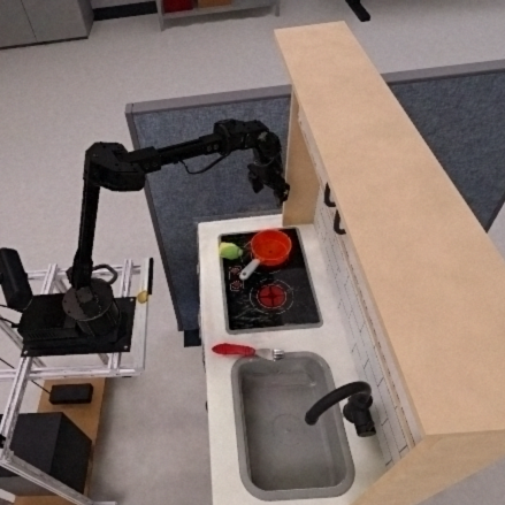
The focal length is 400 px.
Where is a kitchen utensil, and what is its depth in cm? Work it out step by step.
Position in the image: (268, 354)
Edges: (211, 347), (282, 356)
Size in the image = √((282 − 211)² + (356 − 347)²) = 72 px
Physical size ≈ 13.6 cm
Depth = focal length × physical size / size in the image = 400 × 13.6 / 72 = 75.6 cm
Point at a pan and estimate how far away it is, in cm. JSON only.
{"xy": [268, 243], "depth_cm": 94.2}
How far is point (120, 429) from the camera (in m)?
1.395
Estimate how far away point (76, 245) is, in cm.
197.7
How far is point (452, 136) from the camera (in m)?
1.021
